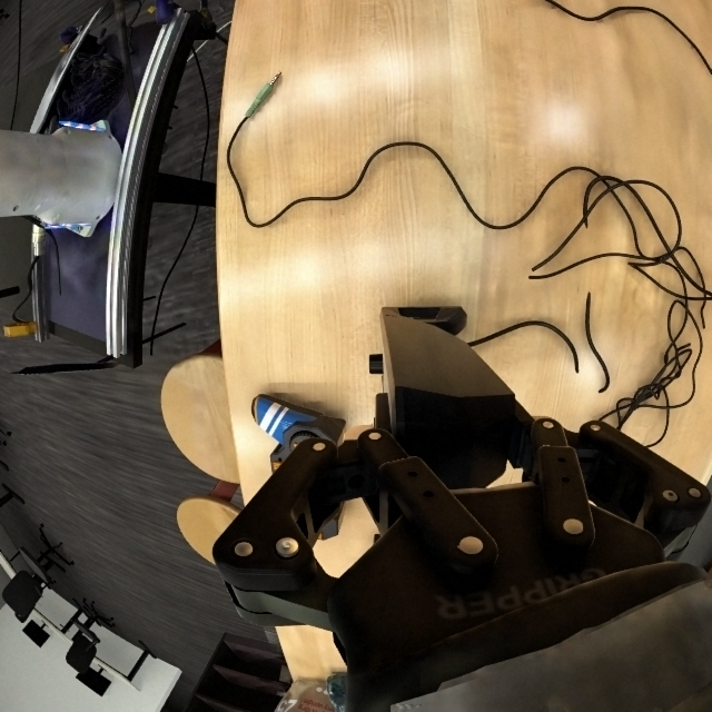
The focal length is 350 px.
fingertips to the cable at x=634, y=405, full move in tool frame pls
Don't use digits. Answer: right: two hundred twenty-five millimetres, down: fifty-three millimetres, forward: ninety-seven millimetres
